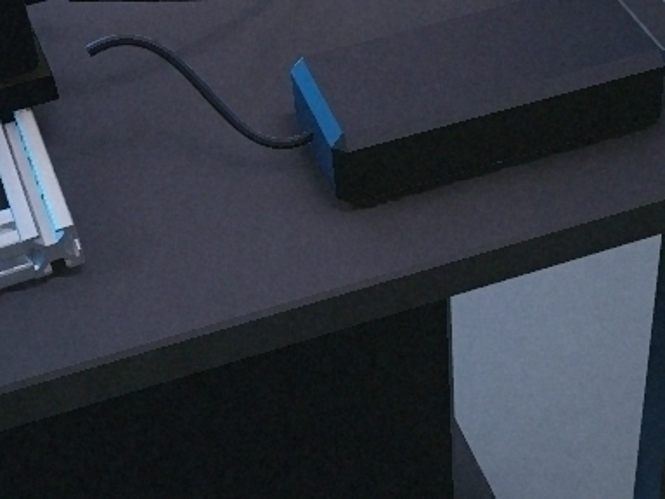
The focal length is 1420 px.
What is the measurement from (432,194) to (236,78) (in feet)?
0.378

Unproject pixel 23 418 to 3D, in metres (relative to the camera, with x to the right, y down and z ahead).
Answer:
(-0.109, 0.060, 0.505)

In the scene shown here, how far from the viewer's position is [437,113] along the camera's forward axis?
52.9 centimetres

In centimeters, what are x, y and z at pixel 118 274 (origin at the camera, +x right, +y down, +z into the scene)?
(-8.0, 0.9, 52.9)

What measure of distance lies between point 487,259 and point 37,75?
0.190 m

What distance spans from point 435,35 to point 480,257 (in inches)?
3.81

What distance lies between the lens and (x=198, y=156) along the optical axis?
0.576 meters

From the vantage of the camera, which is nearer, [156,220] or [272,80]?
[156,220]

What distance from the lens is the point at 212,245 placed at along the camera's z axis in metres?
0.537

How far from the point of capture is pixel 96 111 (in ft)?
1.977

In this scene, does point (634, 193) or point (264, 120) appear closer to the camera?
point (634, 193)

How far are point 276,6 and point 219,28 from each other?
0.030 meters

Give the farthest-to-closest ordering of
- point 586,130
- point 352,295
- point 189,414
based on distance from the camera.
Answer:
point 189,414, point 586,130, point 352,295

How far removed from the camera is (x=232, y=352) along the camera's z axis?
1.696 ft

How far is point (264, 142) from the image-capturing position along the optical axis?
55.4 centimetres

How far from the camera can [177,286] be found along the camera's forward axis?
522 mm

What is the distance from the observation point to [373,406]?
3.105 ft
